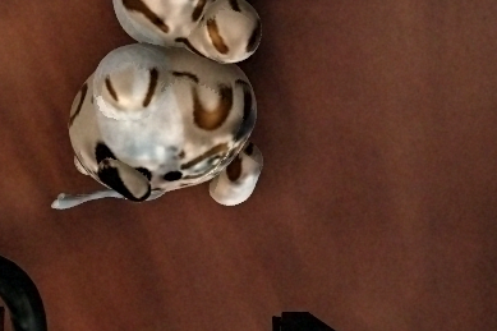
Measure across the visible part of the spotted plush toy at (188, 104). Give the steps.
Physical size ~ 4.2 cm
Edges: (73, 104), (256, 104)
Size in pixels = 256 - 73 = 183 px
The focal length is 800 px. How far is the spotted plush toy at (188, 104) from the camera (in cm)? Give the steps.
Distance = focal length * physical size / size in pixels = 800 * 4.2 / 183 = 18.4 cm
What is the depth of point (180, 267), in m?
0.226
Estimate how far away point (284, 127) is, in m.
0.207
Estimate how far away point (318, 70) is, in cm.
20.0
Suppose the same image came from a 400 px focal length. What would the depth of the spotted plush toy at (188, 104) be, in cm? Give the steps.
Distance = focal length * physical size / size in pixels = 400 * 4.2 / 183 = 9.2 cm
